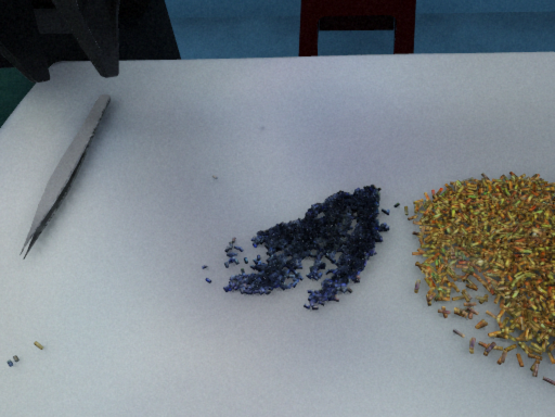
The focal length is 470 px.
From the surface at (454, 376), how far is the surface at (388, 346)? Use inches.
approx. 0.9 inches
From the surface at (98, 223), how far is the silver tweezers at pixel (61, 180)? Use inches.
approx. 1.2 inches
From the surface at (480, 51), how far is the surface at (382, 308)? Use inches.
approx. 62.3 inches
